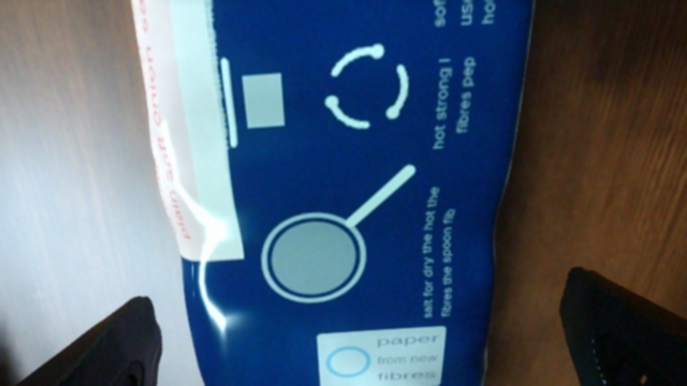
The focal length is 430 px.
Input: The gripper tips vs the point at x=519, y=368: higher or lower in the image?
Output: higher
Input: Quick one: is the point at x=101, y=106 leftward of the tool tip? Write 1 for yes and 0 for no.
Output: 1
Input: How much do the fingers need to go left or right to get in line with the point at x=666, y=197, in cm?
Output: right: 10.9 cm
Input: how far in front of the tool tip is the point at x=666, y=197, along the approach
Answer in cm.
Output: 5.3 cm
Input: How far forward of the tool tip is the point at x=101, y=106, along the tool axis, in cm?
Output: 6.1 cm
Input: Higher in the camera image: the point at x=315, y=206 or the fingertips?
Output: the point at x=315, y=206
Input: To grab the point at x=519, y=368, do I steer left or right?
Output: right
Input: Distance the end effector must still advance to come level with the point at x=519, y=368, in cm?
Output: 4.1 cm
